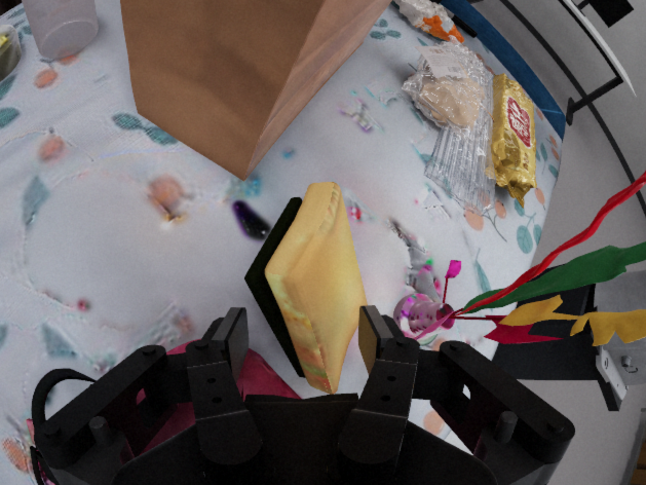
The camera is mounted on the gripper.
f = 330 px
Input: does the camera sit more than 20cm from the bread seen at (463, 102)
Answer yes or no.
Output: yes
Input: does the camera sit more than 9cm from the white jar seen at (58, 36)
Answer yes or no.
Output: yes
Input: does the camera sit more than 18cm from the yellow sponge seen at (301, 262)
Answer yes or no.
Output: no
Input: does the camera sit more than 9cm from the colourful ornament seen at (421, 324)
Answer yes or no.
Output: yes
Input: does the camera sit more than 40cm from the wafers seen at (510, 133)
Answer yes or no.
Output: no
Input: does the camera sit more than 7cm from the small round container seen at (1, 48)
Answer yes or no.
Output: yes
